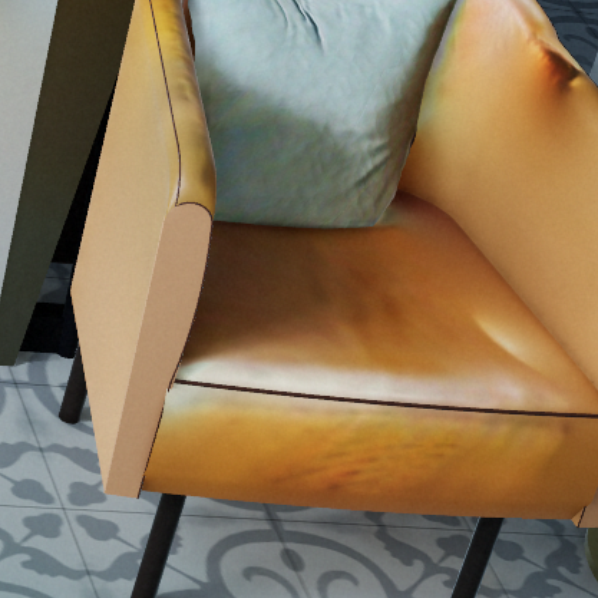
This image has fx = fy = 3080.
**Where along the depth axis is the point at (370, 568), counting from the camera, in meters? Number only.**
4.15

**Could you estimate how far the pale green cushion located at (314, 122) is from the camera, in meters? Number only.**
4.00

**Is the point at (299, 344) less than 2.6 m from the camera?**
no

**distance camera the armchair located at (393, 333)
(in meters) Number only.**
3.85

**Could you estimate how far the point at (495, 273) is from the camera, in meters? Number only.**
4.09

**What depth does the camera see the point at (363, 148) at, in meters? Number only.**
4.05

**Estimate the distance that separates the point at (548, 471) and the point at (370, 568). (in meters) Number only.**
0.38

